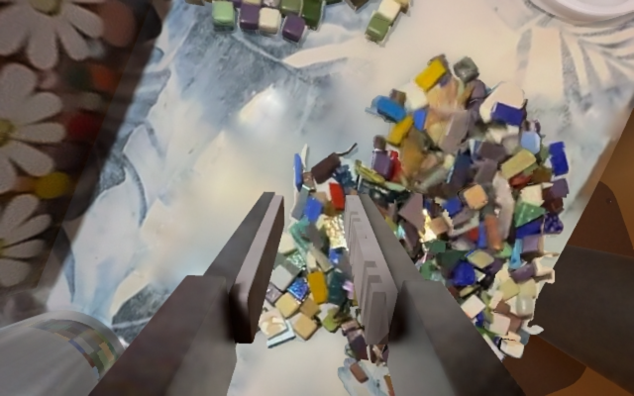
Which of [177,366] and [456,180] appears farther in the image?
[456,180]

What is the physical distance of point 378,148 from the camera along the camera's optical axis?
0.159 metres

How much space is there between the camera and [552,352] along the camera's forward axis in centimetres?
57.2

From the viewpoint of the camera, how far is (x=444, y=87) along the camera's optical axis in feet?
0.520

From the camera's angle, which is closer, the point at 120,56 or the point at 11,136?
the point at 11,136

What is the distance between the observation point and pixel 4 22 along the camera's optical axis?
103mm

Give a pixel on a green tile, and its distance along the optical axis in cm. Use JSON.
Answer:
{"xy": [223, 24], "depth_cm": 15.7}

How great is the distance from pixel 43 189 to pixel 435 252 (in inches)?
9.24

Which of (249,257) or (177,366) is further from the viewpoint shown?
(249,257)

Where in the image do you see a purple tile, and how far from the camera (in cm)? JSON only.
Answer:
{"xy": [379, 159], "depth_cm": 15.3}

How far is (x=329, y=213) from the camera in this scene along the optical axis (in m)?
0.158

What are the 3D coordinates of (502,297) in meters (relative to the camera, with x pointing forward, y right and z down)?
(0.159, 0.120, 0.064)

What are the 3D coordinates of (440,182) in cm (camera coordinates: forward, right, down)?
(15.0, 7.5, -0.9)

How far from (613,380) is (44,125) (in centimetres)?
56.5

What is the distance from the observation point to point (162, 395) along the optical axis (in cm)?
2.2

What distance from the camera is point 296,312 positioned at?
0.159 m

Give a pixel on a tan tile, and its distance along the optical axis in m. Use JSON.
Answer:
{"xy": [472, 200], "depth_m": 0.144}

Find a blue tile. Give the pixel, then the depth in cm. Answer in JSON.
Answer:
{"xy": [557, 153], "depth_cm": 16.0}

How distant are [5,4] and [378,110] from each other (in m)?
0.180

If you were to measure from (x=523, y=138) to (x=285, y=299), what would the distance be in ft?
0.597

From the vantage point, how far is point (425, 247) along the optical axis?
0.153 meters
